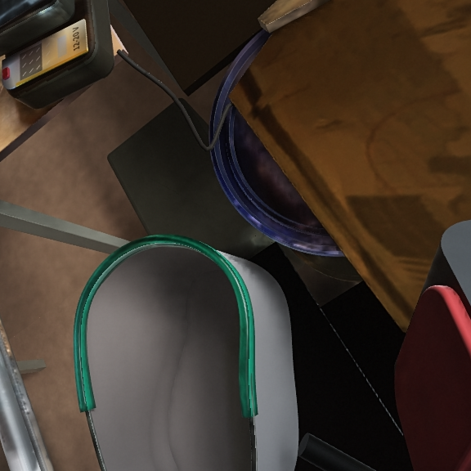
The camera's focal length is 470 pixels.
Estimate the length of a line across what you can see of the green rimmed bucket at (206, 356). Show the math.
Real size ≈ 28.4 cm
Edge pixels: (73, 352), (292, 352)
Size in pixels = 292 − 73 = 219 px
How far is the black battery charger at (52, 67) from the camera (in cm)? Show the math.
Real size ≈ 12.7 cm
Edge pixels: (14, 98), (110, 23)
Size in pixels = √((110 − 14)² + (98 − 23)²) = 122 px
Distance from the camera = focal length × real size ÷ size in pixels = 470 × 12.7 ÷ 122 = 48.9 cm
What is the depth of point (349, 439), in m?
0.653
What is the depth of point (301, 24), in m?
0.537
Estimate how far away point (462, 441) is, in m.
0.073
